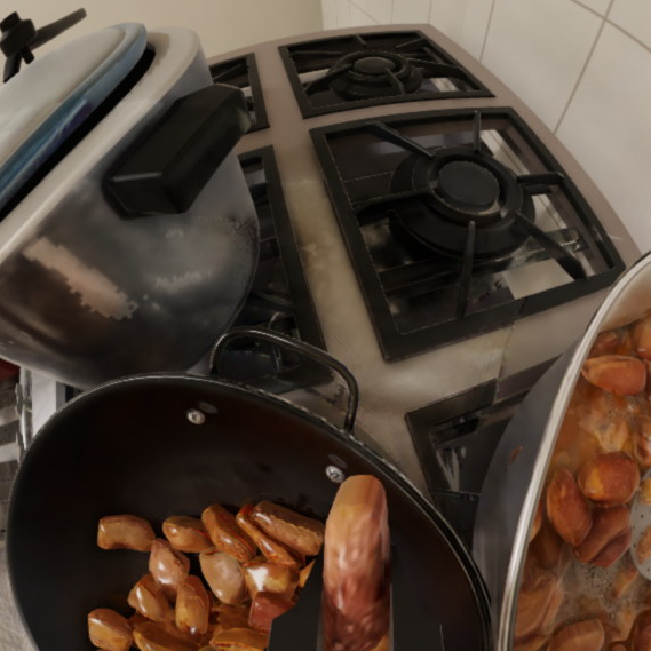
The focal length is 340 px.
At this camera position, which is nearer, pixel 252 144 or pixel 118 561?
pixel 118 561

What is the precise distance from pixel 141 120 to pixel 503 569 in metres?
0.246

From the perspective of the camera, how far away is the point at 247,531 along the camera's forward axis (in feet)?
0.650

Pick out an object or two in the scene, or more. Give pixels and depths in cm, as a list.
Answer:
- black burner grate (509, 309): 28.0 cm
- pressure cooker lid (102, 54): 11.6 cm

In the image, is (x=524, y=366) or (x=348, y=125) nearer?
(x=524, y=366)

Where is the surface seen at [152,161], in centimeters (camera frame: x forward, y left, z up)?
(11.2, 6.9, 6.3)

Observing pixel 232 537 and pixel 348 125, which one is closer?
pixel 232 537

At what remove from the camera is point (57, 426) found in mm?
173

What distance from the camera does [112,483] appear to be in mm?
215

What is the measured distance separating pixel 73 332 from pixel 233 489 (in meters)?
0.153

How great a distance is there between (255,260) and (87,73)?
19.7 centimetres

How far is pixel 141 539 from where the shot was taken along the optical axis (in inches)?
8.12

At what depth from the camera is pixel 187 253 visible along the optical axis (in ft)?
0.614

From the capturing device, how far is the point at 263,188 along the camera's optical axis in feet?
1.191

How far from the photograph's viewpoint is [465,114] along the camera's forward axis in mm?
381

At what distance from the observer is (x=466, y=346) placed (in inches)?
10.90

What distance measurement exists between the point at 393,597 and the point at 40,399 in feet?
1.385

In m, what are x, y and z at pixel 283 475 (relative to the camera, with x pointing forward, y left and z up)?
(0.215, 0.030, -0.100)
